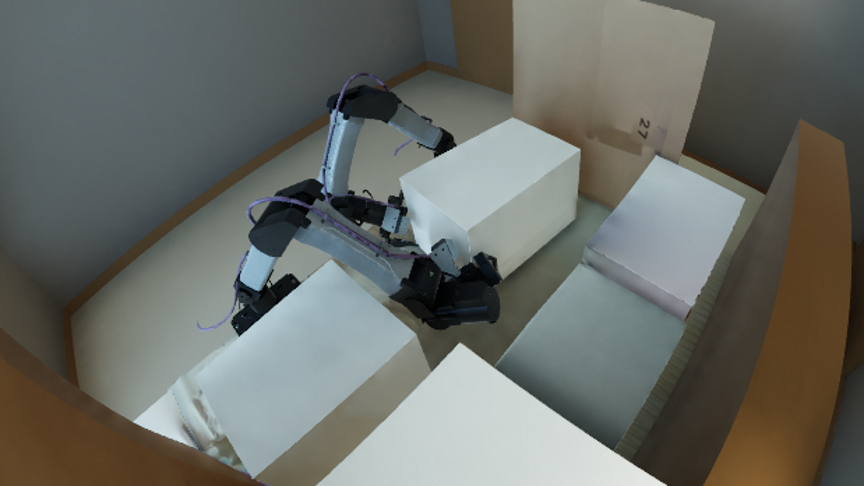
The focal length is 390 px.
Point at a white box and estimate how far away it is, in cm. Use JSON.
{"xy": [515, 210], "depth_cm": 77.4}
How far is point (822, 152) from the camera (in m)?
0.465
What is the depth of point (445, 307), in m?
0.620
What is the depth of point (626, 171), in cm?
90.3
